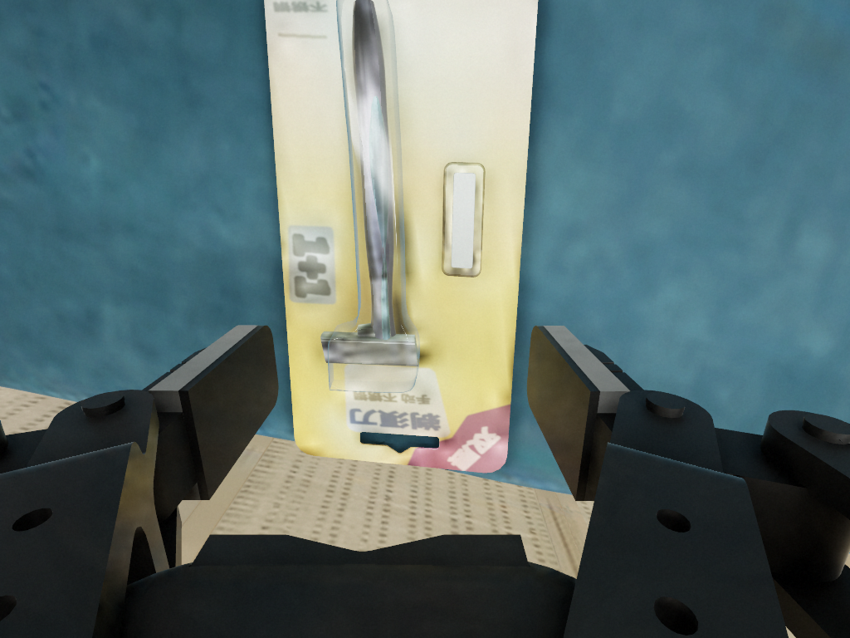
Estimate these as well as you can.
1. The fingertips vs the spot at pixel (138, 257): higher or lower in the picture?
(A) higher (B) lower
B
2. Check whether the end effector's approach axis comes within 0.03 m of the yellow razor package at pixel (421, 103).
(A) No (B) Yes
A
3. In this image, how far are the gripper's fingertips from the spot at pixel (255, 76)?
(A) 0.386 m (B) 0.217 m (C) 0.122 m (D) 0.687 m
C
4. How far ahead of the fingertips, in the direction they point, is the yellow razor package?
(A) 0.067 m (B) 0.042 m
A
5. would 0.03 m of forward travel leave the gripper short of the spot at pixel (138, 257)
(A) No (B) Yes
B
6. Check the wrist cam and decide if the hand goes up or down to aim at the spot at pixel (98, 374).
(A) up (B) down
B
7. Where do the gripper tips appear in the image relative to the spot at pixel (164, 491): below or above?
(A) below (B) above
B
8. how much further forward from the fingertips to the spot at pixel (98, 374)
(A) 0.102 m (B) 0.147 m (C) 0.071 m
C
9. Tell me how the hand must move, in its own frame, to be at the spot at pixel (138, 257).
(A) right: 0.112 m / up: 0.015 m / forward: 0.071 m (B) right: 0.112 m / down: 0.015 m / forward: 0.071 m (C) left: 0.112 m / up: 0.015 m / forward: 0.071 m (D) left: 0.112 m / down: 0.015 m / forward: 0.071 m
C
